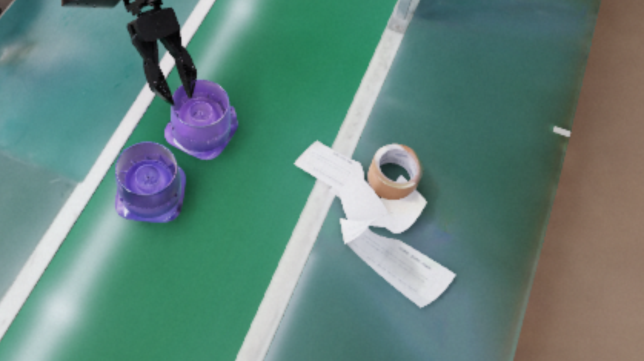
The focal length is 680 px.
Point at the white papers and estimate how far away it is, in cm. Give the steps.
Position in the image: (320, 158)
Endpoints: (306, 150), (451, 281)
Size in the image = √((451 − 306)² + (281 − 150)²) = 195 px
Real size ≈ 39.4 cm
Distance from the camera = focal length × real size ÷ size in the image = 680 × 39.4 ÷ 195 = 137.4 cm
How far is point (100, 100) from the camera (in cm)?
149.1
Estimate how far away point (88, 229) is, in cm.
134.2
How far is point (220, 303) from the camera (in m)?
1.277
